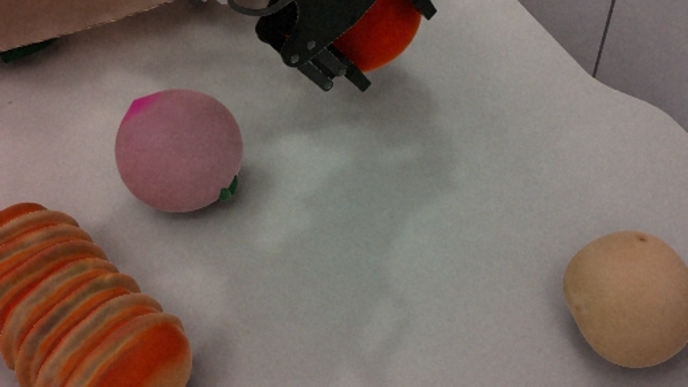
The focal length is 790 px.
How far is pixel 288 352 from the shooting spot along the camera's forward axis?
1.199 feet

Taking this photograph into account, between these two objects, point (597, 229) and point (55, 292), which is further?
point (597, 229)

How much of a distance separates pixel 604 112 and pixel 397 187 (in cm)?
14.4

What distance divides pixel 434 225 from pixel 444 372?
91 mm

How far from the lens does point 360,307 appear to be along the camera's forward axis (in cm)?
38.3

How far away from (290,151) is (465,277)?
133 mm

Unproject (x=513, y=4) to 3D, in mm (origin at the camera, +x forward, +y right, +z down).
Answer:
(570, 123, -137)

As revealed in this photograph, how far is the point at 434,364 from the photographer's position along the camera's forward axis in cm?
36.0

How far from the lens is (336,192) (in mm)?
438

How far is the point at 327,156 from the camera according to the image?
1.508ft

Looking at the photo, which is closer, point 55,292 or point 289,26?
point 55,292

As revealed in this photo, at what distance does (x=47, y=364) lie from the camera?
12.69 inches

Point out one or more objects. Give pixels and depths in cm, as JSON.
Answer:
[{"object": "pink round toy", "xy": [204, 161], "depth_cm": 39.5}, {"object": "beige round food", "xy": [626, 315], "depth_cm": 32.5}]

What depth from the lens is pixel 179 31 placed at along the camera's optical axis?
554 millimetres

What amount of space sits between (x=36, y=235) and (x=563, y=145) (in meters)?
0.292

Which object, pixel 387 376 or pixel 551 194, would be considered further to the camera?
pixel 551 194

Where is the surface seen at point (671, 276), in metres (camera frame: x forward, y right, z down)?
(0.327, 0.136, 0.034)

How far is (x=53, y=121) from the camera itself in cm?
48.7
